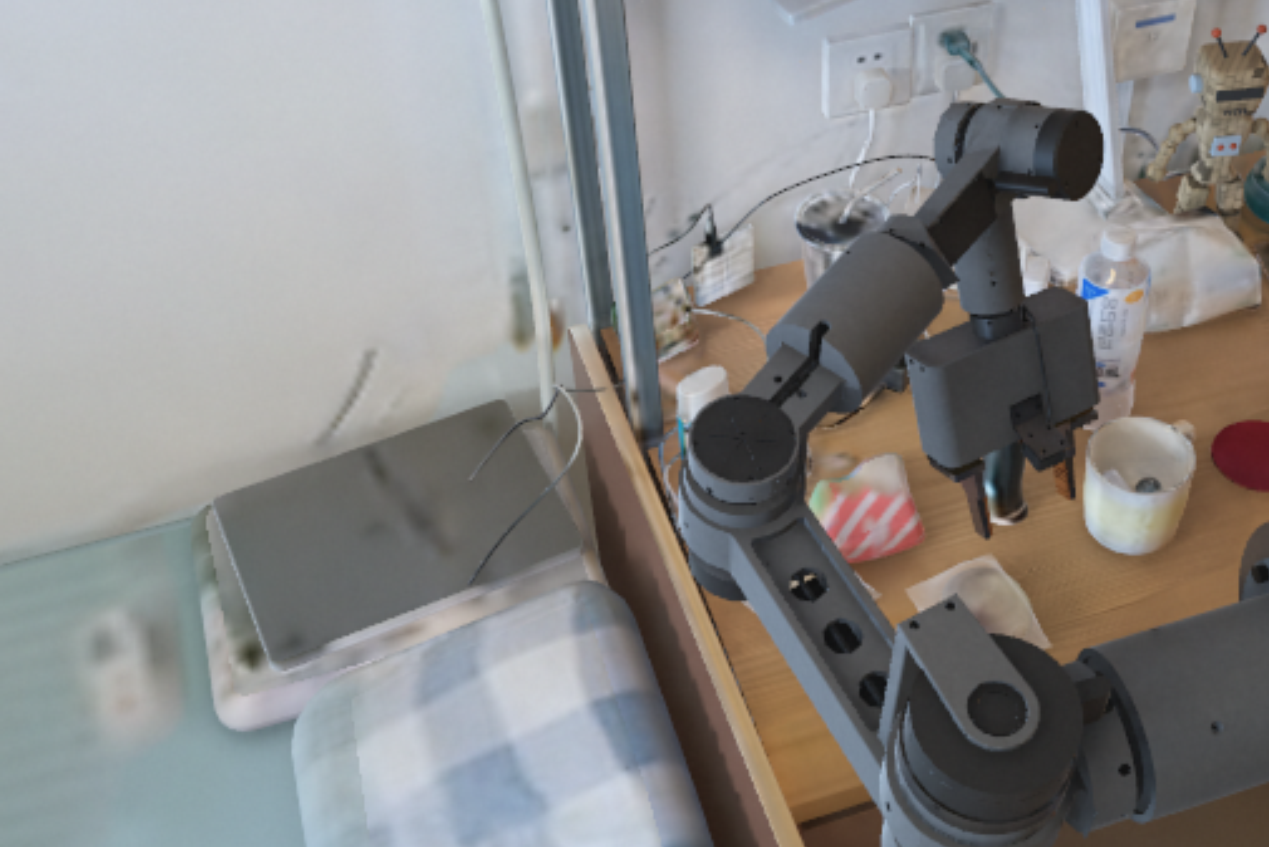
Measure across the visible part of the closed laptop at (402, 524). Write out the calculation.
Physical span: about 28.5 cm
Opposite edges: (241, 587), (544, 470)
Span in pixels = sqrt((544 - 241)^2 + (587 - 470)^2) = 325 px
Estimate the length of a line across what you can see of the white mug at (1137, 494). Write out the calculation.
Physical span: about 11.3 cm
Opposite edges: (1133, 555), (1144, 417)
Span in pixels = sqrt((1144 - 1133)^2 + (555 - 417)^2) = 138 px
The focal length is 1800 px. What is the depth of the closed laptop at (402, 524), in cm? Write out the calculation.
Depth = focal length * physical span / span in pixels = 1800 * 28.5 / 325 = 157.8 cm
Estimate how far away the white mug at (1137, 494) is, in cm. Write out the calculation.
Depth = focal length * physical span / span in pixels = 1800 * 11.3 / 138 = 147.4 cm
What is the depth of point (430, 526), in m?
1.625
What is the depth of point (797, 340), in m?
1.080
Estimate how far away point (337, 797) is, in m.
1.353
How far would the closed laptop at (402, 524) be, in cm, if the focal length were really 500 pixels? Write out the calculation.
Depth = focal length * physical span / span in pixels = 500 * 28.5 / 325 = 43.8 cm
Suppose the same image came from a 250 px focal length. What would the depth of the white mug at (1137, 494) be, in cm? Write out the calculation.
Depth = focal length * physical span / span in pixels = 250 * 11.3 / 138 = 20.5 cm
